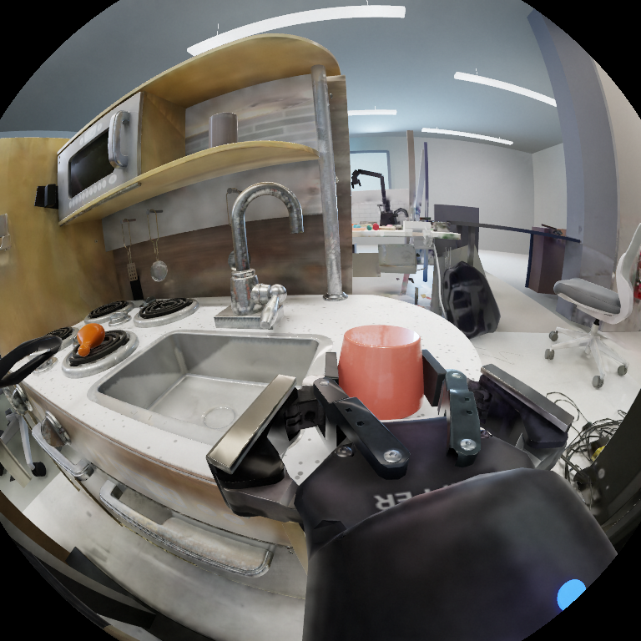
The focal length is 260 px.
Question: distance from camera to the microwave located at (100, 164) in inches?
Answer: 11.6 inches.

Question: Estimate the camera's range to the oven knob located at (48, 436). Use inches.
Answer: 7.0 inches.

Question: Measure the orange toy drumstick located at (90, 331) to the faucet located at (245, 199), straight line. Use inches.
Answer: 11.1 inches.

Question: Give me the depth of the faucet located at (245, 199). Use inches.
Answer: 12.0 inches.

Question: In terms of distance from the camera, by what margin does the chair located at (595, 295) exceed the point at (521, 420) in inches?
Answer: 27.7 inches.

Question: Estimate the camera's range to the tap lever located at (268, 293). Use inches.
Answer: 13.4 inches.

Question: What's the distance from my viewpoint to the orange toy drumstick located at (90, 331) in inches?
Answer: 10.2 inches.

